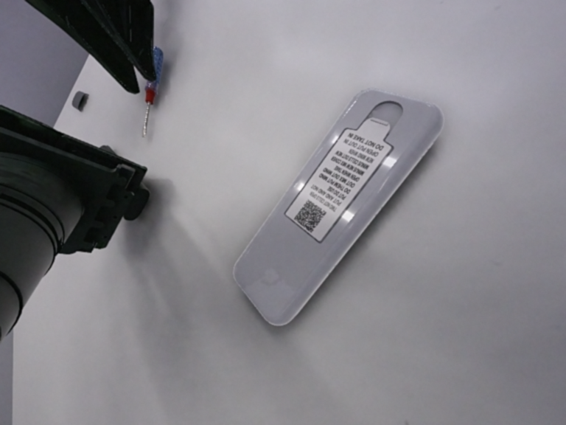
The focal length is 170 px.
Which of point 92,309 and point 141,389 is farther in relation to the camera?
point 92,309

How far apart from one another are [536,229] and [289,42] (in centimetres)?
19.2

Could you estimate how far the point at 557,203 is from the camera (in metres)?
0.066

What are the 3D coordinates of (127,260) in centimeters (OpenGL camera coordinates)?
(-17.3, -5.3, -18.9)

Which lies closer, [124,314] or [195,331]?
[195,331]

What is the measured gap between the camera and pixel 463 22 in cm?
9.1

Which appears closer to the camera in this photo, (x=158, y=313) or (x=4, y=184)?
(x=4, y=184)

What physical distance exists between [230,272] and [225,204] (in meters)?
0.054

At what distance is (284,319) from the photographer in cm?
8.5

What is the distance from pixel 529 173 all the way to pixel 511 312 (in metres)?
0.057

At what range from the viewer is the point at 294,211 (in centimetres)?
9.0

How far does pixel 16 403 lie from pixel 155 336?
1.106 ft

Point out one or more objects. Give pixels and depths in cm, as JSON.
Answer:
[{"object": "white remote battery cover", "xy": [332, 186], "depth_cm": 8.4}, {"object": "white remote control", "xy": [307, 261], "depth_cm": 8.3}]

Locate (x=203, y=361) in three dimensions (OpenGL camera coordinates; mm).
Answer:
(-57, -107, -123)

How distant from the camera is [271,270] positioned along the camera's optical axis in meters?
0.090

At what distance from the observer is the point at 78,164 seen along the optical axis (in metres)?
0.118

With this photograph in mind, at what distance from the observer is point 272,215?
0.317 ft

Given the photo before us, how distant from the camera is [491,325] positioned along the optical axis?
68mm
